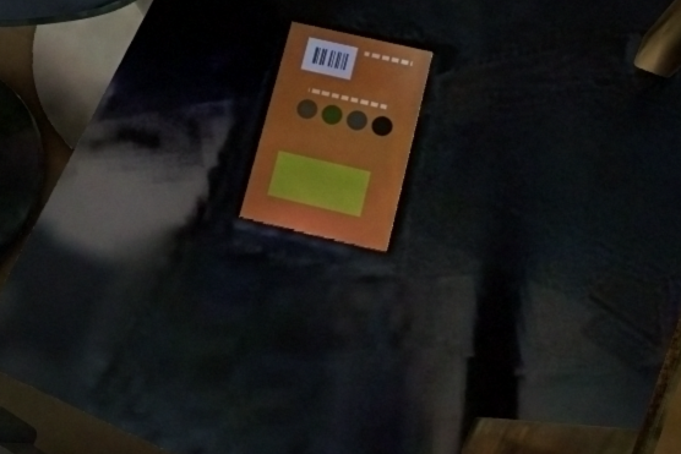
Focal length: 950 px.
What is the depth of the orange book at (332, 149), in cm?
88.0
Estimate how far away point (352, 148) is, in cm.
84.2
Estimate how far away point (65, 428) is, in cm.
120.2
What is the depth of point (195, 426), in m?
0.797
